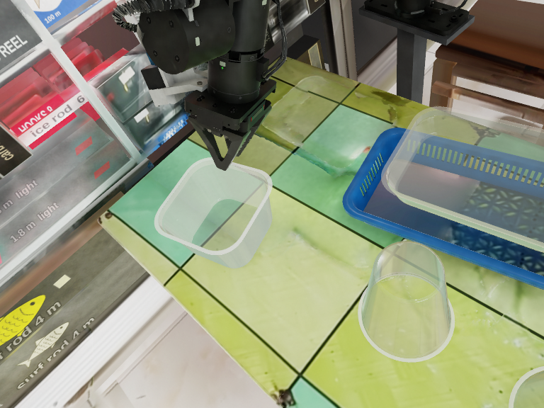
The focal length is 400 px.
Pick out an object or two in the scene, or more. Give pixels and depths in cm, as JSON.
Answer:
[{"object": "rectangular clear container", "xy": [494, 190], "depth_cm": 46.3}, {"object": "clear round cup", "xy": [403, 314], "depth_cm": 38.0}, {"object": "clear square container", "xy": [203, 203], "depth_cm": 62.2}]

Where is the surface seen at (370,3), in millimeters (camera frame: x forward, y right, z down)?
(823, 201, -407)

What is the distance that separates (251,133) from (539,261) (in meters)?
0.371

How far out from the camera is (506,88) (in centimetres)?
94.6

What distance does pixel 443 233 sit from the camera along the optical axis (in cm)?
52.1

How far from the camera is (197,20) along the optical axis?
1.048 ft

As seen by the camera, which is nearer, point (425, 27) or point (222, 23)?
point (222, 23)

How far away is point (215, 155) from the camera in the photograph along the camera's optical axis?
486mm

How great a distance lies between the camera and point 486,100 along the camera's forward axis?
97.2 centimetres

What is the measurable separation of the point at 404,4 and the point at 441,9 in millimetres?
72

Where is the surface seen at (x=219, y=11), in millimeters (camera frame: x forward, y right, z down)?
(337, -43, -160)

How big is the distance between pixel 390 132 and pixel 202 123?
28.6 centimetres

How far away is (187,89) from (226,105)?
0.186ft

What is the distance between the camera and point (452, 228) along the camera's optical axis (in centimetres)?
52.1

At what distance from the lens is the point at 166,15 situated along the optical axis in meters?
0.313

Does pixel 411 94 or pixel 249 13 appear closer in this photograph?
pixel 249 13

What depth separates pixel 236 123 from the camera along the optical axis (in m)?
0.410

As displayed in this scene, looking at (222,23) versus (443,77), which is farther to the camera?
(443,77)
